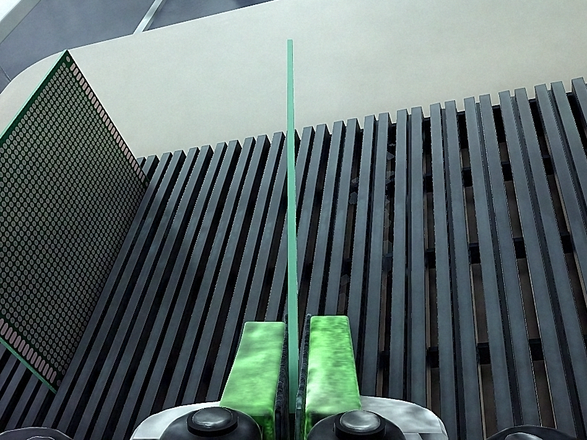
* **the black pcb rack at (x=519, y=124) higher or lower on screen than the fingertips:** higher
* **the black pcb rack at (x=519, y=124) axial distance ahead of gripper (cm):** 16.7
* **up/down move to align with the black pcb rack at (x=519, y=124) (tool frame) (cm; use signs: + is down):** -4.0
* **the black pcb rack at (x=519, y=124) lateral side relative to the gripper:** right
